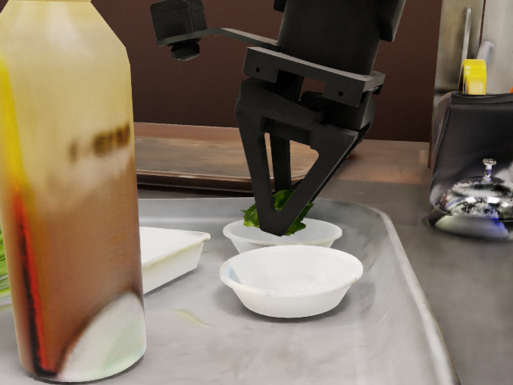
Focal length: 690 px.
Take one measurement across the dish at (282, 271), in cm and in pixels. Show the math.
Actual span ≈ 6.6 cm
Edge pixels: (222, 281), (356, 281)
Span in the image = 356 − 222 = 134 px
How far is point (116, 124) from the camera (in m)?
0.245
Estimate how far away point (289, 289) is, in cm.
37.2
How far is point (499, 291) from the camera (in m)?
0.391
